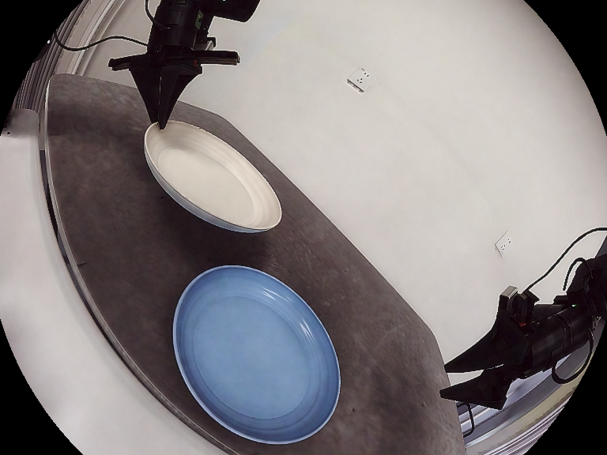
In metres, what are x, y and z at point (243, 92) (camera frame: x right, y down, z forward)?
(-0.268, -0.597, 0.815)

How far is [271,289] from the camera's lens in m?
0.28

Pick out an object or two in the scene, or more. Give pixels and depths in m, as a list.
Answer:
- white plate (216, 176): 0.272 m
- blue plate (276, 373): 0.194 m

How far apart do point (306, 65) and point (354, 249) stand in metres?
0.77

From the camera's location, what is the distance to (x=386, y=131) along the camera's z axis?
70.7 centimetres

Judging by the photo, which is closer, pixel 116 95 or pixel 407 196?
pixel 116 95

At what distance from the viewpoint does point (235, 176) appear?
319 millimetres

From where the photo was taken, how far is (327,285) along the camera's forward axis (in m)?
0.43

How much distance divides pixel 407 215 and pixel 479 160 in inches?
14.99

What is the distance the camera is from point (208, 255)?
0.26 metres

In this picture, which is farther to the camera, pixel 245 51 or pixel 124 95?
pixel 245 51

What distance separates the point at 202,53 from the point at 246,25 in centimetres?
100.3

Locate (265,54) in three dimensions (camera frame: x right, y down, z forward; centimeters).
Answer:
(-17.1, -77.5, 75.0)

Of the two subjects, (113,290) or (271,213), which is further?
(271,213)

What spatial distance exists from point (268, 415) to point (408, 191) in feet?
2.56

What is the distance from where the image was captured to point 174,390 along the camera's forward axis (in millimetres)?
115

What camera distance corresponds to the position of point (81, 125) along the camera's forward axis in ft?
0.62

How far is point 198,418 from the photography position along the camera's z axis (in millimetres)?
110
